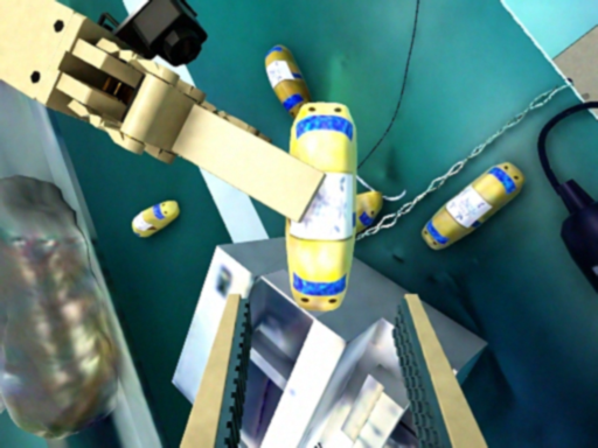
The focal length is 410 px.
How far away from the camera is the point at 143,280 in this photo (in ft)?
2.026

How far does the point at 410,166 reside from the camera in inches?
14.65

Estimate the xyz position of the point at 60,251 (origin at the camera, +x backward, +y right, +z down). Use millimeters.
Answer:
(-642, -378, 43)

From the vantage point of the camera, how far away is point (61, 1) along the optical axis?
743 mm

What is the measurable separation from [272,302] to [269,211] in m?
0.169

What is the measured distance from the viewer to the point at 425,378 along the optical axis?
114 millimetres

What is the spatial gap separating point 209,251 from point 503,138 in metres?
0.367

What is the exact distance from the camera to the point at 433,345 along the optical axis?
12.2 centimetres

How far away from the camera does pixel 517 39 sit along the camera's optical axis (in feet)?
1.056

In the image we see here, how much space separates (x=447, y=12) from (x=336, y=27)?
0.363 feet

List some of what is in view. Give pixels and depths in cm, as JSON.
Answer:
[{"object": "yellow rounded block", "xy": [312, 142], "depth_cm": 15.6}, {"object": "black cable", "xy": [549, 175], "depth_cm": 28.7}, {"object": "yellow oblong block", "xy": [278, 67], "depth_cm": 41.4}]

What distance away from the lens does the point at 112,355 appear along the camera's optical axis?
0.646m

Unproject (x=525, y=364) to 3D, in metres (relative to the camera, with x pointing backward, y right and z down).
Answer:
(-0.323, 0.180, 0.112)

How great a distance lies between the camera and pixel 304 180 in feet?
0.478

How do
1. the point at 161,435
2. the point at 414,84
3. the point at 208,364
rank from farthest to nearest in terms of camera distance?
the point at 161,435, the point at 414,84, the point at 208,364

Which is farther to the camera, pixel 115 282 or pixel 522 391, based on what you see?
pixel 115 282

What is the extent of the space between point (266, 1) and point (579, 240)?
398 mm

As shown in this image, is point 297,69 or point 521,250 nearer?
point 521,250
